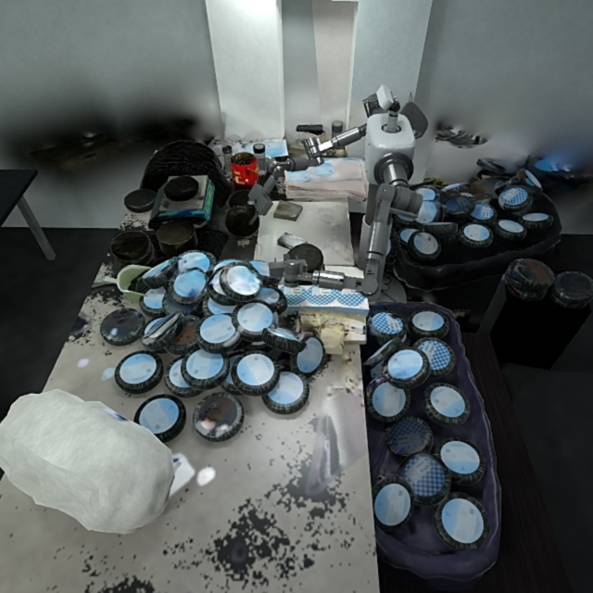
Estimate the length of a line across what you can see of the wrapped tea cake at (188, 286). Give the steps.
Actual span ≈ 19.2 cm
Edges: (174, 301), (204, 272)
Span in the image = √((204 - 174)² + (301 - 272)²) = 42 px
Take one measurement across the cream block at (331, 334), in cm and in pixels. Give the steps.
Actual span ≈ 13.5 cm
Edges: (330, 353), (333, 324)
Span in the image = √((333 - 330)² + (353 - 324)²) = 29 px
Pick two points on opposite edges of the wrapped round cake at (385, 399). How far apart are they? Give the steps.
Actual span ≈ 20.1 cm
Edges: (366, 389), (405, 411)
Span in the image = √((405 - 366)² + (411 - 389)²) = 45 px
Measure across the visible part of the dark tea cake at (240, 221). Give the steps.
Actual span ≈ 19.0 cm
Edges: (224, 221), (259, 221)
Span in the image = 259 - 224 = 35 px
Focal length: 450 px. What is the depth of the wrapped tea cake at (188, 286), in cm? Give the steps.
Depth = focal length · actual span / span in the image = 450 · 19.2 / 42 = 205.7 cm
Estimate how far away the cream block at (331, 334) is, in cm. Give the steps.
Depth = focal length · actual span / span in the image = 450 · 13.5 / 29 = 209.5 cm
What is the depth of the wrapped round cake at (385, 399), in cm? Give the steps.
Depth = focal length · actual span / span in the image = 450 · 20.1 / 45 = 201.0 cm
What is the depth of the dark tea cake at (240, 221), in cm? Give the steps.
Depth = focal length · actual span / span in the image = 450 · 19.0 / 35 = 244.3 cm
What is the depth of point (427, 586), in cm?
164.1
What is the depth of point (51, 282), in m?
3.362
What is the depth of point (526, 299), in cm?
242.8
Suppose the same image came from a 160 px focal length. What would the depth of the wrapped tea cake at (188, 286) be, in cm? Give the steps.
Depth = focal length · actual span / span in the image = 160 · 19.2 / 42 = 73.1 cm
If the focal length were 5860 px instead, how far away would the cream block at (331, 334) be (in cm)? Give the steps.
Depth = focal length · actual span / span in the image = 5860 · 13.5 / 29 = 2727.9 cm
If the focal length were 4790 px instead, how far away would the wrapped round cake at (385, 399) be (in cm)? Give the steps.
Depth = focal length · actual span / span in the image = 4790 · 20.1 / 45 = 2139.5 cm
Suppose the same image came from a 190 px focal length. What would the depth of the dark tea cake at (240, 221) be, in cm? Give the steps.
Depth = focal length · actual span / span in the image = 190 · 19.0 / 35 = 103.1 cm
